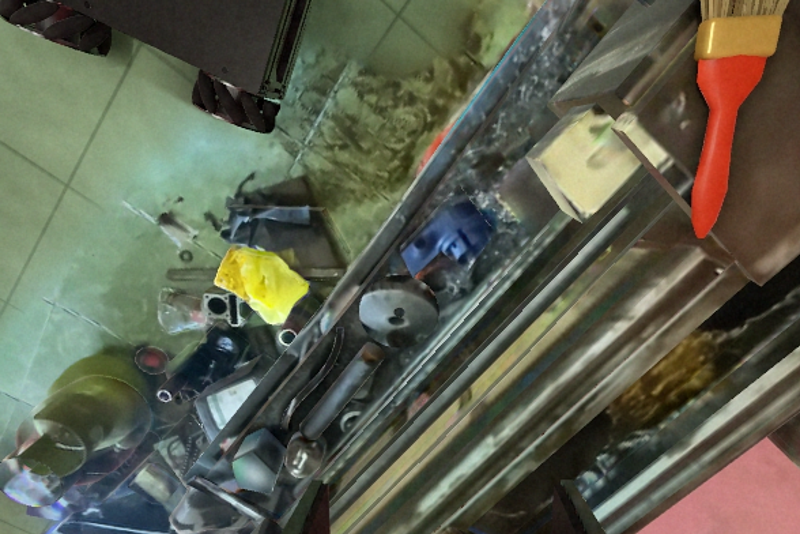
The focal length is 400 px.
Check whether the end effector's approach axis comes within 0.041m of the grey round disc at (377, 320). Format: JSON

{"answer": false}

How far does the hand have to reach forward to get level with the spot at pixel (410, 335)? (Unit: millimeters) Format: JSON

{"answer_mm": 371}

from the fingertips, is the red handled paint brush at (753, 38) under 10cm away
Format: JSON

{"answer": false}

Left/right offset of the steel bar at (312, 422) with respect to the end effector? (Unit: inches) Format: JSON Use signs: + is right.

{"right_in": -6.5}

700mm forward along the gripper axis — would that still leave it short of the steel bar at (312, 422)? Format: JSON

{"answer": false}

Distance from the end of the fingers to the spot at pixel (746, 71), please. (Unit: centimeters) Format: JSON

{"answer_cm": 25.5}

